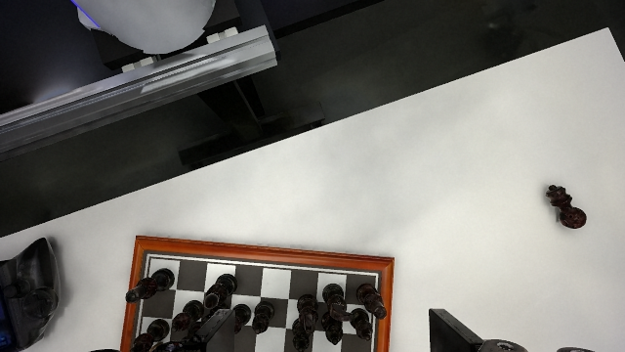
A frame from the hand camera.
> What distance is there between the spot at 471,77 and the black bishop @ 228,285? (in mm) Digits only.
480
> Work out how far the black bishop @ 228,285 is from the camera's viewpoint. (in mm) Digits only.
413
> Give me the depth of the black rook @ 164,277. (in mm) Digits only.
416
> The spot at 0,314 and the black rook @ 164,277: distance? (in mm) Digits only.
208
> The black pawn @ 180,323 is how far from the camera? (in mm) Digits only.
368
> From this vantage point, how far off is the spot at 175,156? (in mm) Digits only.
1197
